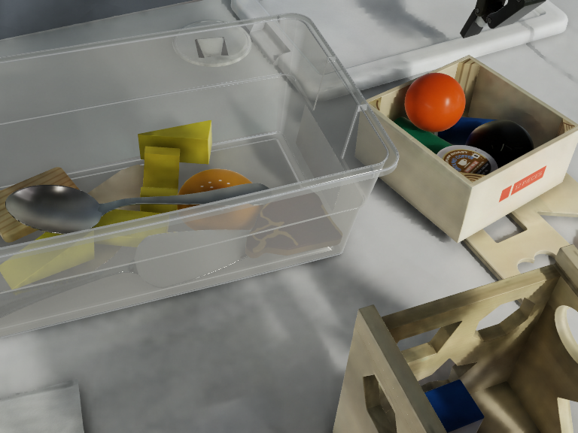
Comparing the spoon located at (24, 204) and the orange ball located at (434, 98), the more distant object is the orange ball.
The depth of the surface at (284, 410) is 51.9 centimeters.
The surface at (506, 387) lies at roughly 53.4 centimeters from the camera.
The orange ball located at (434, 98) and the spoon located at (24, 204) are 33.8 centimeters apart.
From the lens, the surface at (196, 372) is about 53.6 centimeters away.
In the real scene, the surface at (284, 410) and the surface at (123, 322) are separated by 13.6 centimeters, point to point.
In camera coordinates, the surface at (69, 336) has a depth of 55.0 centimeters.
